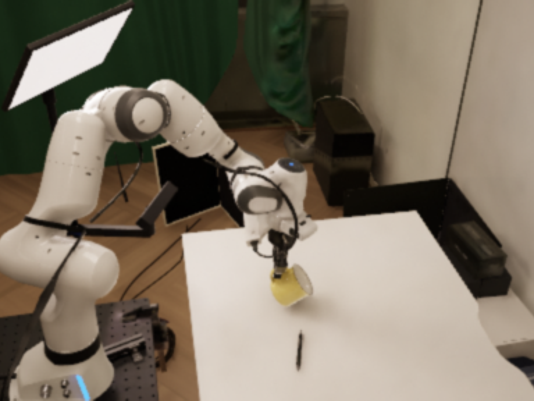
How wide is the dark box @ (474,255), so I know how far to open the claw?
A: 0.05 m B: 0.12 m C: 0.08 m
B
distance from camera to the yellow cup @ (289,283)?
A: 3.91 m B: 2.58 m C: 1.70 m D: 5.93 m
C
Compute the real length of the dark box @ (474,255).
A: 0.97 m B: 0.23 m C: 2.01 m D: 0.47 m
B
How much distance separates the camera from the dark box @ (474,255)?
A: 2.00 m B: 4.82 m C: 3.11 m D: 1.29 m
A
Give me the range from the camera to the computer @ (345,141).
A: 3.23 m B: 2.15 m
A
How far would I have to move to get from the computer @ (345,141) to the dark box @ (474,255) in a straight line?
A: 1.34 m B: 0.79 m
A
